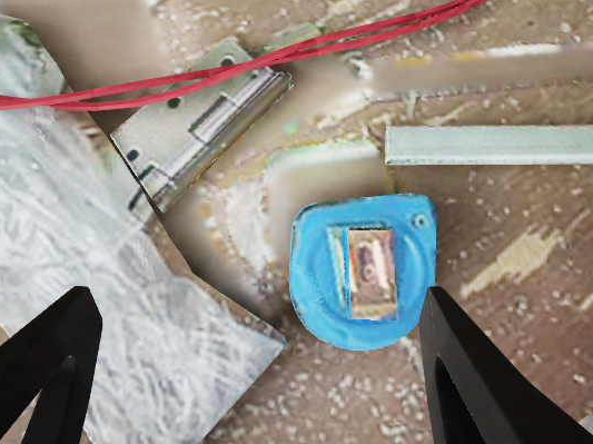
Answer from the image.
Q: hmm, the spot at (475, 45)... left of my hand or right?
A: right
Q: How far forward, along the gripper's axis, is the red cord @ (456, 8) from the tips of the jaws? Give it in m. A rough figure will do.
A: approximately 0.14 meters
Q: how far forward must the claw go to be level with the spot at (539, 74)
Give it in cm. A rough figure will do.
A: approximately 13 centimeters
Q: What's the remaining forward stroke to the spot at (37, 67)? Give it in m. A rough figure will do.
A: approximately 0.12 meters
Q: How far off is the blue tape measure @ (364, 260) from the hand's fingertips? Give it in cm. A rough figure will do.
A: approximately 6 centimeters
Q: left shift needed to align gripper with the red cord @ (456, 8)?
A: no
